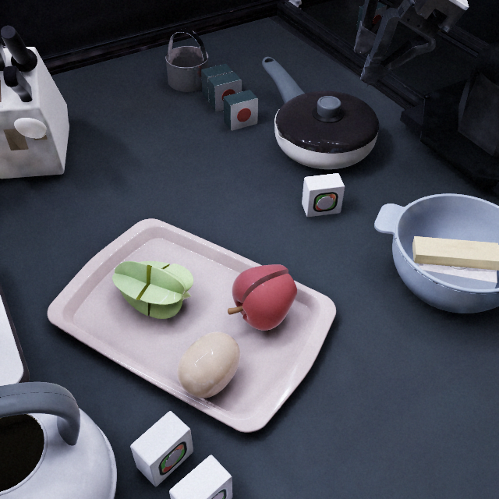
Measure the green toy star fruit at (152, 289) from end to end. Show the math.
True size ~ 6.5 cm
Edge pixels: (114, 284), (190, 294)
Apparent size = sqrt((190 - 114)**2 + (294 - 284)**2) = 77 px
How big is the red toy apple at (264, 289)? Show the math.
True size ~ 5.5 cm
Edge pixels: (247, 323), (277, 264)
Apparent size = sqrt((277 - 247)**2 + (323 - 264)**2) = 66 px
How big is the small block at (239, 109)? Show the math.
True size ~ 4.2 cm
Edge pixels: (223, 114), (257, 105)
Apparent size = sqrt((257 - 223)**2 + (114 - 105)**2) = 35 px
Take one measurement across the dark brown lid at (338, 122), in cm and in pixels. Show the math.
True size ~ 11.2 cm
Edge pixels: (276, 122), (378, 122)
Apparent size = 378 - 276 = 102 px
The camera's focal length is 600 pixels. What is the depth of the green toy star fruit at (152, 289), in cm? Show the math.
Depth = focal length * true size / apparent size = 600 * 6.5 / 77 = 50.6 cm
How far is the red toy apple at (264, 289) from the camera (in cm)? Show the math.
Depth = focal length * true size / apparent size = 600 * 5.5 / 66 = 50.0 cm
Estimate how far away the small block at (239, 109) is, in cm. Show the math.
Depth = focal length * true size / apparent size = 600 * 4.2 / 35 = 72.0 cm
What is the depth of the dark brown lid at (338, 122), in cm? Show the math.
Depth = focal length * true size / apparent size = 600 * 11.2 / 102 = 65.9 cm
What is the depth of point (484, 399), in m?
0.474
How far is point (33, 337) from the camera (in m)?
0.509
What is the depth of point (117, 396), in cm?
47.2
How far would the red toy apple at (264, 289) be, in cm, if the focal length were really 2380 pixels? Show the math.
Depth = focal length * true size / apparent size = 2380 * 5.5 / 66 = 198.3 cm
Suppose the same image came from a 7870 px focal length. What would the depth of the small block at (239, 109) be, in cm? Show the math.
Depth = focal length * true size / apparent size = 7870 * 4.2 / 35 = 944.4 cm
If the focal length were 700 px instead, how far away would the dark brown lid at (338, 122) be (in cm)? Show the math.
Depth = focal length * true size / apparent size = 700 * 11.2 / 102 = 76.9 cm
